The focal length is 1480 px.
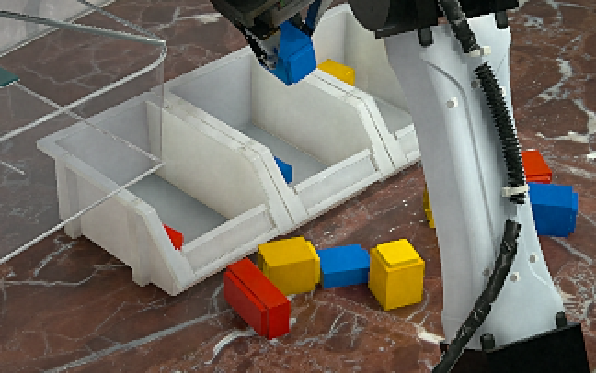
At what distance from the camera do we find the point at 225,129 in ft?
4.03

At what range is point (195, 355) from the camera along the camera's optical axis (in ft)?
3.65

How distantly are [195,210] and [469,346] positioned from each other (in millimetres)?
432

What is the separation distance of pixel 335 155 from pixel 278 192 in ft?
0.41

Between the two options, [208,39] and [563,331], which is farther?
[208,39]

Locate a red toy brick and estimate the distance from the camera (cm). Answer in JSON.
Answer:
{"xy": [275, 304], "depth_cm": 111.2}

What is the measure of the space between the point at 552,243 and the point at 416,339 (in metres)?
0.18

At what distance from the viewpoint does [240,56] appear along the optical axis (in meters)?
1.33

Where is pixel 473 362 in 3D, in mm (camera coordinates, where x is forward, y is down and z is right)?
(885, 106, 106)

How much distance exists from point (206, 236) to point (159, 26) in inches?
17.63

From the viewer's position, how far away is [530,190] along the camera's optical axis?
49.01 inches

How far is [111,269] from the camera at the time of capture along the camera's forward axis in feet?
3.94

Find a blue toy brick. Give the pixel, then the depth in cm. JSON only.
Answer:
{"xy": [335, 269], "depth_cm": 117.6}

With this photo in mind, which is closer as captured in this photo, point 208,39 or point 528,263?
point 528,263

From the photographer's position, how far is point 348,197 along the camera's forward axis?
4.203 ft

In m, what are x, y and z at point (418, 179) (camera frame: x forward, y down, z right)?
(1.316, -0.006, 0.107)

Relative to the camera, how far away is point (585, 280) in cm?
119.4

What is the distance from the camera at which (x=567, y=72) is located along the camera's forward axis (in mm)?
1478
